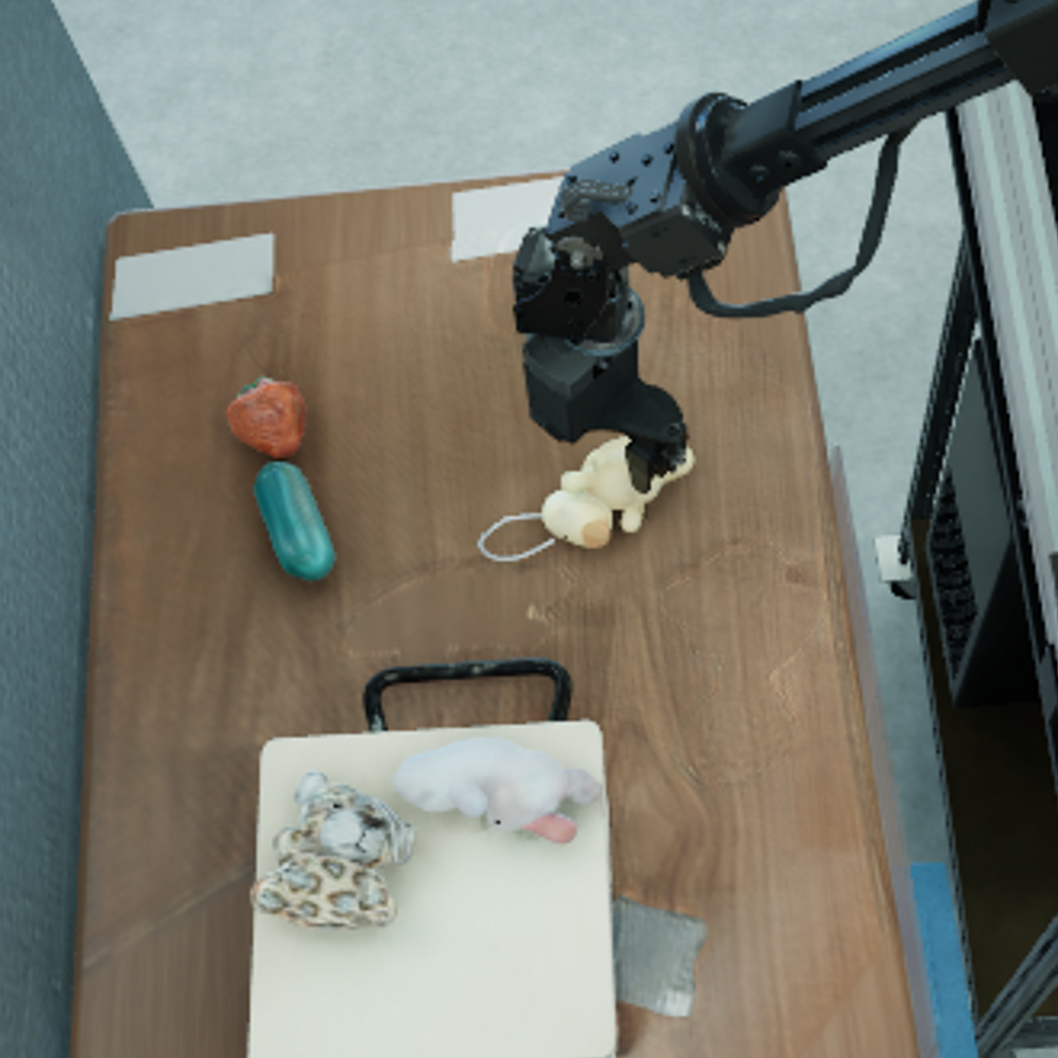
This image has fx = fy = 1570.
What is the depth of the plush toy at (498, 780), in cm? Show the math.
Physical size: about 3.6 cm
Edge pixels: (487, 823), (510, 740)
Apparent size = sqrt((510 - 487)^2 + (823 - 740)^2) = 86 px
Distance from the camera = focal length * physical size / apparent size = 1570 * 3.6 / 86 = 65.7 cm
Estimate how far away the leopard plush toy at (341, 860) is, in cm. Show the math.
Physical size: about 6.0 cm
Edge pixels: (312, 929), (370, 795)
Apparent size = sqrt((370 - 312)^2 + (929 - 795)^2) = 146 px
Distance from the camera = focal length * physical size / apparent size = 1570 * 6.0 / 146 = 64.5 cm
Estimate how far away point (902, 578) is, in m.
1.47
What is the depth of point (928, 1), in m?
1.84
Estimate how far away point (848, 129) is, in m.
0.56
